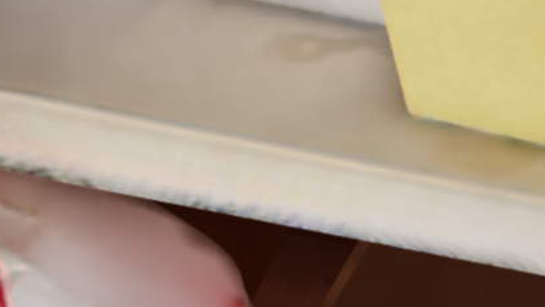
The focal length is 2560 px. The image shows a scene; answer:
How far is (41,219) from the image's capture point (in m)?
0.745

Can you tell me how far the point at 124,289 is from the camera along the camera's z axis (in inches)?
29.44

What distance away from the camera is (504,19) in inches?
24.24

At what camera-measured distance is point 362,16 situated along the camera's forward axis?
0.685 meters

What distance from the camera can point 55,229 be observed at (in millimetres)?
743

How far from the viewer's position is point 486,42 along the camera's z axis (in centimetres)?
62.6

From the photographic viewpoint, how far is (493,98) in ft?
2.101

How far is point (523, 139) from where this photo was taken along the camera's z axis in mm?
647
